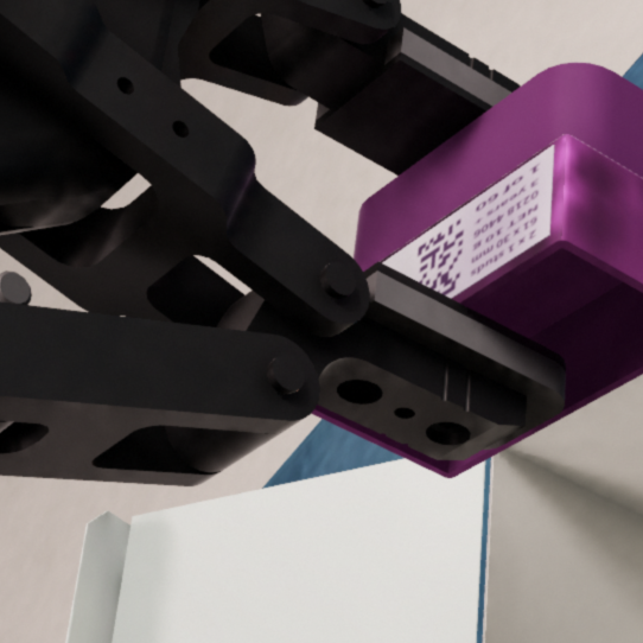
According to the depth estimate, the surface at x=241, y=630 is 39.4 centimetres from the camera.
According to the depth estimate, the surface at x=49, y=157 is 24.9 centimetres from the camera.
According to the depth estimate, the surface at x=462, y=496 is 38.6 centimetres from the camera.
